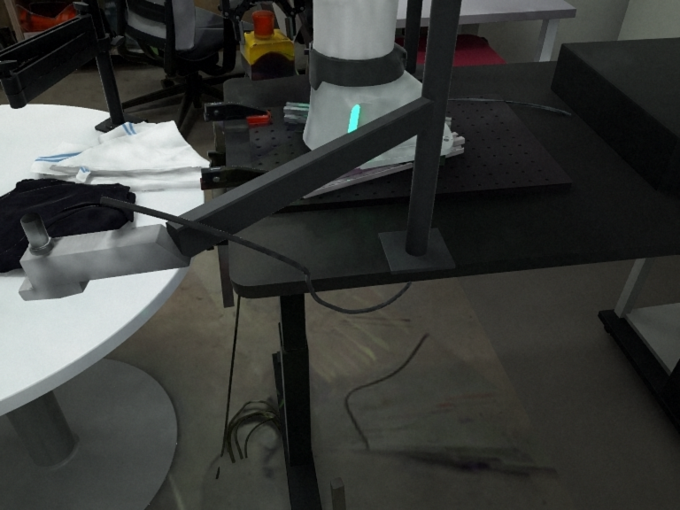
1. how far is it the emergency stop button seen at 274,57 to the black stand seen at 74,44
[m]
0.378
2. Is the spot at pixel 367,14 or the black stand seen at 74,44 the nearer one?
spot at pixel 367,14
3. Of the spot at pixel 258,181 and the emergency stop button seen at 274,57, which is a longer way from the camera?
emergency stop button seen at 274,57
4. Which of the two, the spot at pixel 661,171 or the spot at pixel 344,159, is further from the camera?
spot at pixel 661,171
5. distance from camera to the spot at pixel 567,260, in m?
0.755
6. For the spot at pixel 129,117 and the spot at pixel 237,405, whose distance to the camera is larger?
spot at pixel 237,405
7. Tell me the distance between the spot at pixel 258,181 and the spot at pixel 567,260. [m]
0.453
8. What distance separates the spot at pixel 237,405 from the spot at pixel 661,171, in m?
1.153
